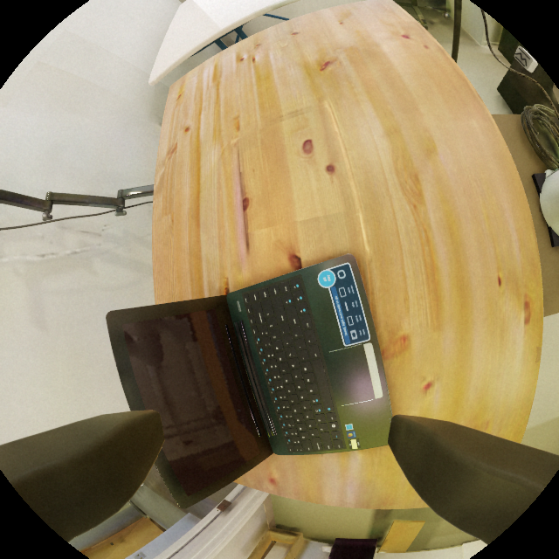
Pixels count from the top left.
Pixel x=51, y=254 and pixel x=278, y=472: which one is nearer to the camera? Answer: pixel x=278, y=472
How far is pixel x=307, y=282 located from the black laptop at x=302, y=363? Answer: 4.5 in
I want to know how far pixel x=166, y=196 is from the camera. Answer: 18.9 in
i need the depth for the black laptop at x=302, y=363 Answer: 12.3 in
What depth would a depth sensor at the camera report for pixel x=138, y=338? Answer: 9.8 in
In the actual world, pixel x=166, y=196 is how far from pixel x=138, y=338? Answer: 14.4 in
